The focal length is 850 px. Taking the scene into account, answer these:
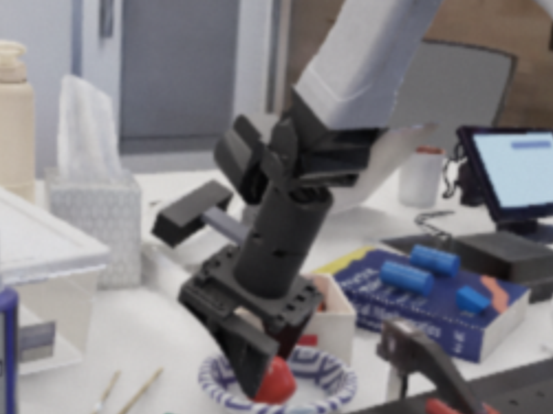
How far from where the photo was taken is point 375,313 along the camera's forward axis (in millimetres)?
1009

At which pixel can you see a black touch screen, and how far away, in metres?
(514,175), 1.445 metres

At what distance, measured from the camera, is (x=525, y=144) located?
1499 mm

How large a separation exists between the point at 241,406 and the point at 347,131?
0.849ft

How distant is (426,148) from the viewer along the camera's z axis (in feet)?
5.503

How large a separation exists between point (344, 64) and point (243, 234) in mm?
206

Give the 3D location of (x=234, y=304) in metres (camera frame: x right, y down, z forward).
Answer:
(-0.037, 0.088, 0.768)

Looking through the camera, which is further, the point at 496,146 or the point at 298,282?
the point at 496,146

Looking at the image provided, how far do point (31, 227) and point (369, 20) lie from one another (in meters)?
0.473

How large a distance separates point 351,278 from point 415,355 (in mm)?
547

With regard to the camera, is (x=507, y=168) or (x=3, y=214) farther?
(x=507, y=168)

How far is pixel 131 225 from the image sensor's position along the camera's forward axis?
42.36 inches

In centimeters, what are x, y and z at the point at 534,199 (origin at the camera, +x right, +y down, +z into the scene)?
(44.4, -1.4, 144.3)

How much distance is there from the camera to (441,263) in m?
1.090

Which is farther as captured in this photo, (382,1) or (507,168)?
(507,168)

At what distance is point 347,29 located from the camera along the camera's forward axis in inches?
24.91

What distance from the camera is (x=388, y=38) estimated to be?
2.001 ft

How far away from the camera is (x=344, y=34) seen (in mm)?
635
